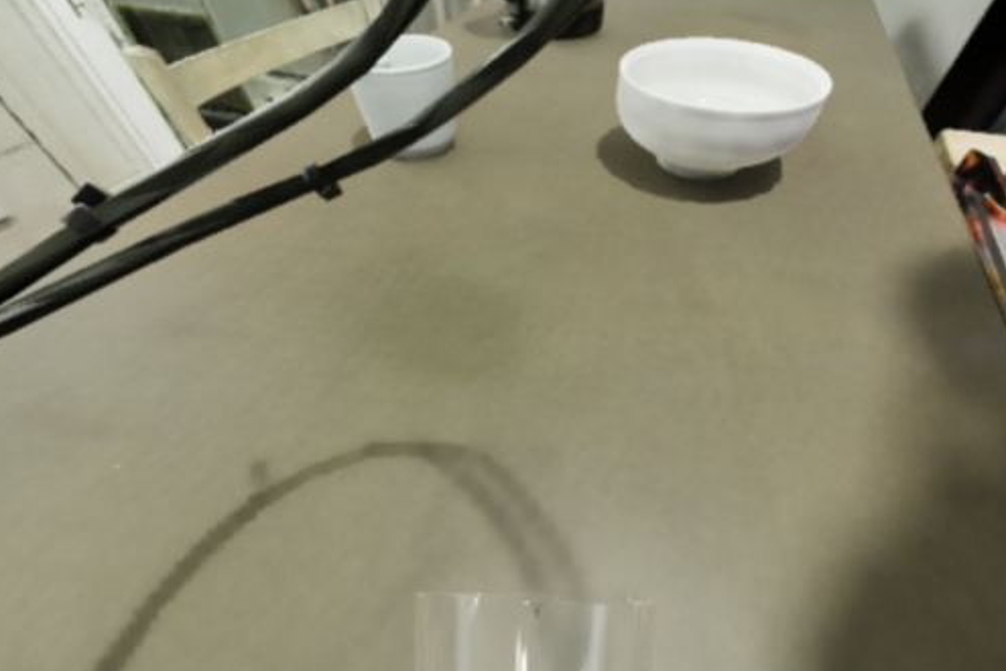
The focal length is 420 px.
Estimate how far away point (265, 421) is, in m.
0.222
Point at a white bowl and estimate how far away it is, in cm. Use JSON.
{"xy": [696, 127], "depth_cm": 30.3}
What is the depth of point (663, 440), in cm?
21.6
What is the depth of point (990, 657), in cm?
16.0
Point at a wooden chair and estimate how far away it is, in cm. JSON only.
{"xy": [348, 21], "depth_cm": 71.6}
